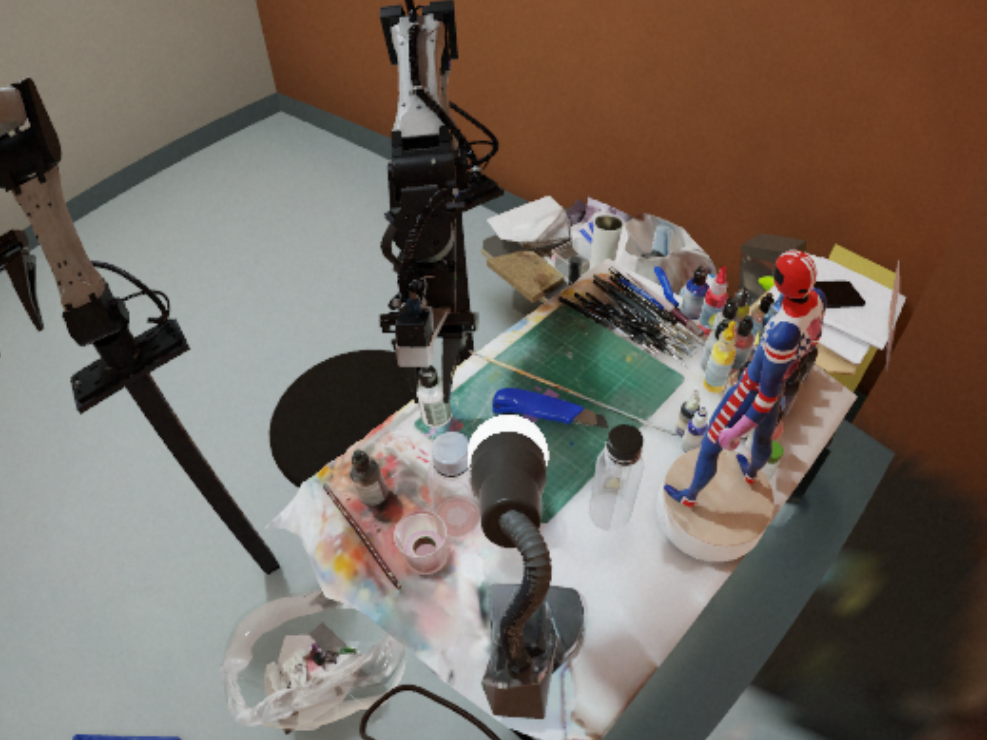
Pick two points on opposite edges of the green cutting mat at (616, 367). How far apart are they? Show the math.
Real size ≈ 22.5 cm
Opposite edges: (527, 331), (674, 391)
Size in pixels = √((674 - 527)² + (391 - 331)²) = 159 px
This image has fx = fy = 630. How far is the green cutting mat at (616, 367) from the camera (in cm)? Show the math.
Depth = focal length × real size / size in pixels = 630 × 22.5 / 159 = 89.2 cm
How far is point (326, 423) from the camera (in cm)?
119.8
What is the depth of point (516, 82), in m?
1.842
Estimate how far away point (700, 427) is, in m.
0.709
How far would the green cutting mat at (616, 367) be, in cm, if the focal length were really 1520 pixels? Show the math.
Depth = focal length × real size / size in pixels = 1520 × 22.5 / 159 = 215.1 cm
